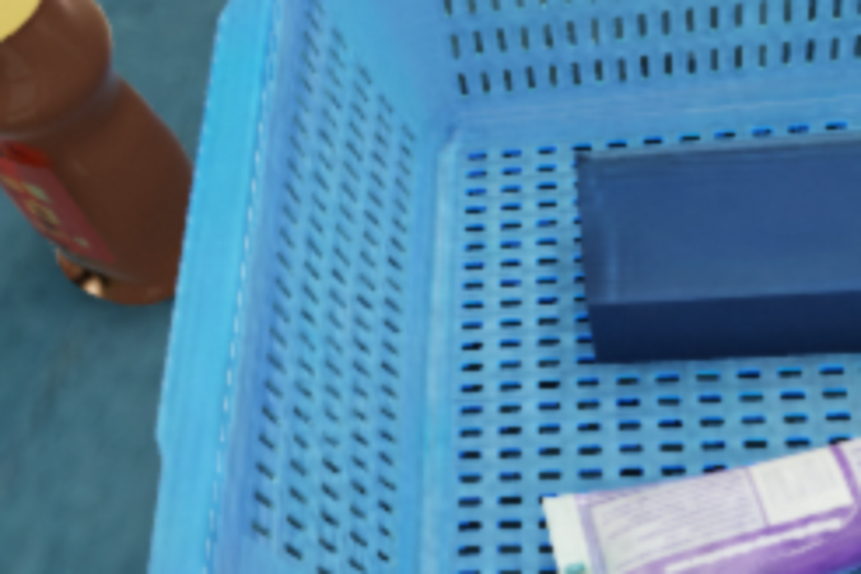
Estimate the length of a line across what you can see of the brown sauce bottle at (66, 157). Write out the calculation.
Real size ≈ 5.3 cm
Endpoints: (7, 193), (150, 108)
Apparent size = √((150 − 7)² + (193 − 108)²) = 166 px
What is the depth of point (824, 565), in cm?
32.9
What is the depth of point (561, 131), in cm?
43.6
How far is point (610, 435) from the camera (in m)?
0.377
